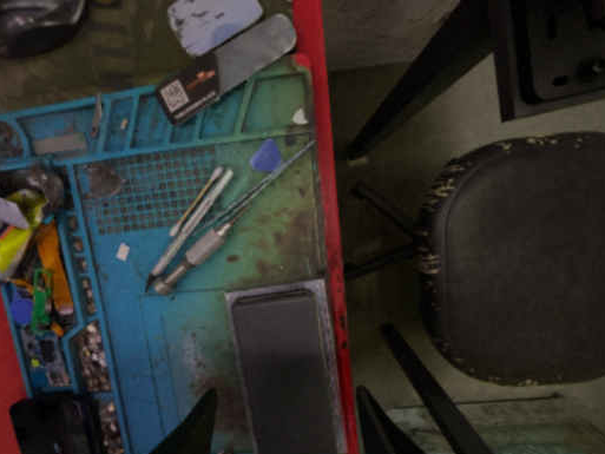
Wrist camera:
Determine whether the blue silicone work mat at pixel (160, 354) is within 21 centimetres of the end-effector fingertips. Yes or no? Yes.
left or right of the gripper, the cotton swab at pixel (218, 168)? Left.
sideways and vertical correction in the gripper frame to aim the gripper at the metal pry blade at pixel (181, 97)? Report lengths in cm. 8.5 centimetres to the left, 21.5 centimetres up.
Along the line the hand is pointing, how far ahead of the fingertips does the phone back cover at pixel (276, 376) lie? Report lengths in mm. 55 millimetres.
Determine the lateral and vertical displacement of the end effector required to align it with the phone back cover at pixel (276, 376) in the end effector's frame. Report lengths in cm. 1.1 centimetres to the left, 1.6 centimetres down.
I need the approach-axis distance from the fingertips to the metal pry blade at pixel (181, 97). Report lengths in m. 0.044 metres.
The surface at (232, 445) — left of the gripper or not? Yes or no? Yes.
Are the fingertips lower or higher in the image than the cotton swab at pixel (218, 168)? Lower.
